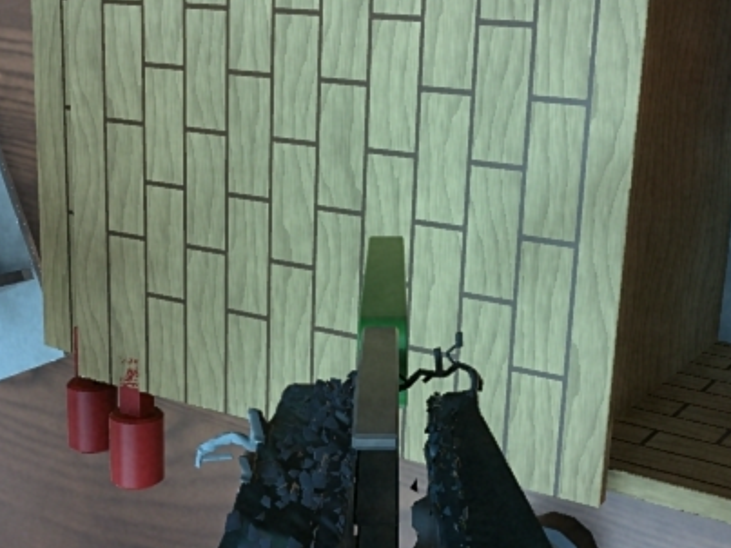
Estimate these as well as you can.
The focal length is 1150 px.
Input: How much distance separates the camera from the surface at (x=463, y=325)? (Unit: cm) Reply in plain English.
Output: About 27.9 centimetres.
Input: Let me know the depth of the surface at (x=510, y=349). (Unit: cm) Reply in plain English.
Output: That's 27.3 centimetres.
Input: which is deeper the surface at (x=136, y=331) or the surface at (x=8, y=459)
Reply in plain English.
Output: The more distant is the surface at (x=8, y=459).
Input: how far is it the surface at (x=8, y=459) to the surface at (x=510, y=349)
(Unit: cm) Reply in plain English.
Output: My estimate is 42.7 centimetres.
Input: Camera-to-surface at (x=595, y=180) range? (Unit: cm) Reply in plain English.
Output: I'd estimate 25.5 centimetres.
Input: What's the z-distance of the surface at (x=178, y=280) from the camera? (Unit: cm) Reply in plain English.
Output: Roughly 32.1 centimetres from the viewpoint.
Input: At what distance from the camera does the surface at (x=510, y=532) appear? (Unit: cm) Reply in plain English.
Output: Its depth is about 7.9 centimetres.
